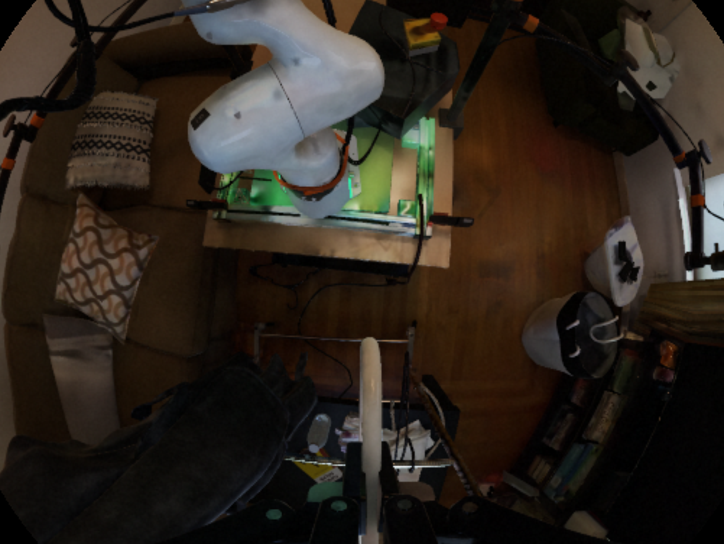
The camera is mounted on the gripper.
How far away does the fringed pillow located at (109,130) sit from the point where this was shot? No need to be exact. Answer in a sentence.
From the look of it, the fringed pillow located at (109,130) is 76 centimetres from the camera.
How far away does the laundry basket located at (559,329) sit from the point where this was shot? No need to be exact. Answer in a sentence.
From the look of it, the laundry basket located at (559,329) is 103 centimetres from the camera.
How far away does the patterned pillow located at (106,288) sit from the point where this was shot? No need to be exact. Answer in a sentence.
From the look of it, the patterned pillow located at (106,288) is 77 centimetres from the camera.
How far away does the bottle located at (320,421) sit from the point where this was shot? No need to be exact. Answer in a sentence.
From the look of it, the bottle located at (320,421) is 84 centimetres from the camera.
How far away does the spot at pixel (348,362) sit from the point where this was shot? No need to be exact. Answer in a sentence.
From the look of it, the spot at pixel (348,362) is 137 centimetres from the camera.
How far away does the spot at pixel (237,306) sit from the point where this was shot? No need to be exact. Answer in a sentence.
From the look of it, the spot at pixel (237,306) is 139 centimetres from the camera.
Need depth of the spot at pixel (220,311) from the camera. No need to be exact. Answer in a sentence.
The range from the camera to the spot at pixel (220,311) is 123 centimetres.
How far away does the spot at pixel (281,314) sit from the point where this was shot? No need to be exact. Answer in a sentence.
Looking through the camera, the spot at pixel (281,314) is about 139 centimetres away.
